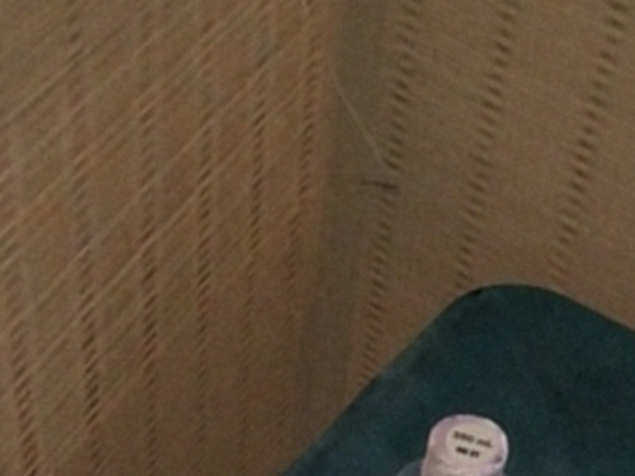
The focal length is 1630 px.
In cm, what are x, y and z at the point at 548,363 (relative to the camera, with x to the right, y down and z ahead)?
(12.8, 7.0, 91.3)

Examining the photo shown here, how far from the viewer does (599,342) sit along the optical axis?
0.928 meters

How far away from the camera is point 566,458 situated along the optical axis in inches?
33.88

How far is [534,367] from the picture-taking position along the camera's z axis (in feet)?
2.986

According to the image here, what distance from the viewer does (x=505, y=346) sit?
921 millimetres

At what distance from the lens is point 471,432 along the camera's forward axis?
0.631m

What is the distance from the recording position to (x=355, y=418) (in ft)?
2.861

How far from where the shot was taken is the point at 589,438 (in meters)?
0.873

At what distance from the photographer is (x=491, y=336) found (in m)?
0.926

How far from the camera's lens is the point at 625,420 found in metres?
0.885
